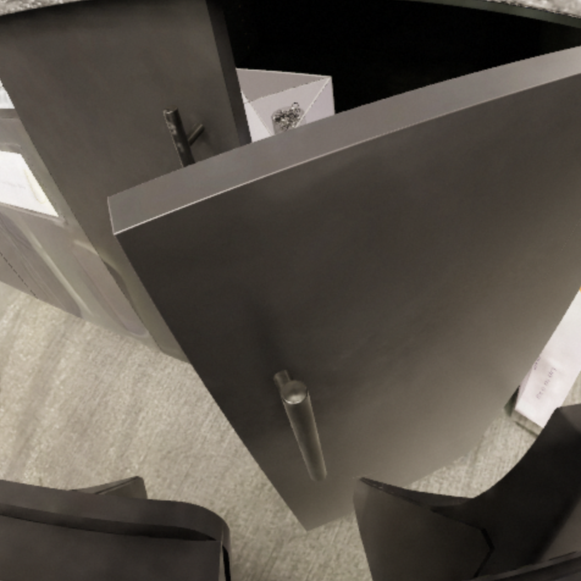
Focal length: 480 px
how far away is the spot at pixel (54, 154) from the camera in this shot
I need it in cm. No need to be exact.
52 centimeters
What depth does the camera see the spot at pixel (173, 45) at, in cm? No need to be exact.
33 centimeters
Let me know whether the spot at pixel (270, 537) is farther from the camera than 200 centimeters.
nope
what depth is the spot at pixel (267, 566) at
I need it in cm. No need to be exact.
78 centimeters
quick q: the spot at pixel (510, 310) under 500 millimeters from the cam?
yep
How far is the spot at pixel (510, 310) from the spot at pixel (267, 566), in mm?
700 millimeters
